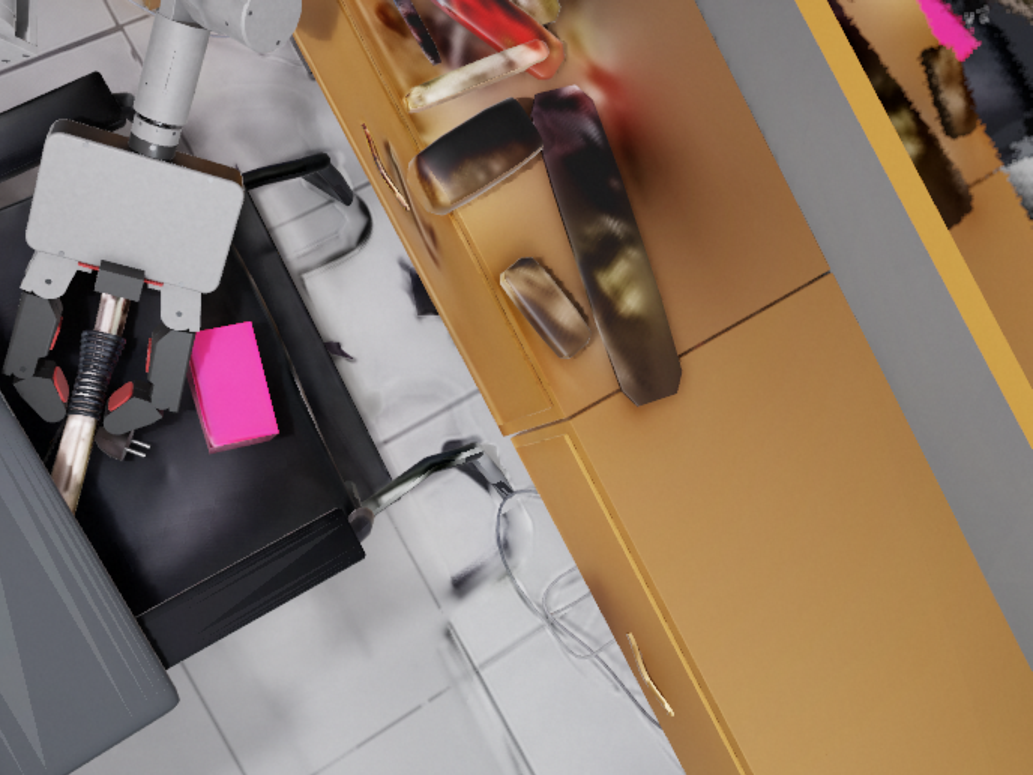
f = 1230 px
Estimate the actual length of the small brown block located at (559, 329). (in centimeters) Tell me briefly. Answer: Approximately 10 cm.
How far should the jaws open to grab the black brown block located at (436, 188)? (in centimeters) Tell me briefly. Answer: About 6 cm, judging by the image.
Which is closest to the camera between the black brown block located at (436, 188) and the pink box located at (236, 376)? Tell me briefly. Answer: Going with the black brown block.
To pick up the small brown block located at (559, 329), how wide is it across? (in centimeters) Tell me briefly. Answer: Close to 4 cm.
